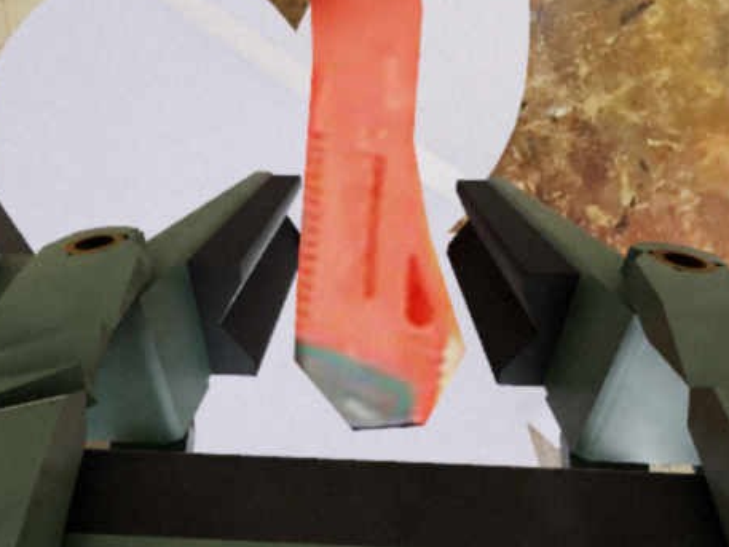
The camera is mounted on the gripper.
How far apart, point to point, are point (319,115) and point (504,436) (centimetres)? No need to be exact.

21

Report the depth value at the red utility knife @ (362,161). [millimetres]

96

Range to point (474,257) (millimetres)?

86

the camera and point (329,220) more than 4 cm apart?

yes

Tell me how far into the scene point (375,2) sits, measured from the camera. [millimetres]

97

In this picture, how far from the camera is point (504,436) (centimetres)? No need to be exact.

22

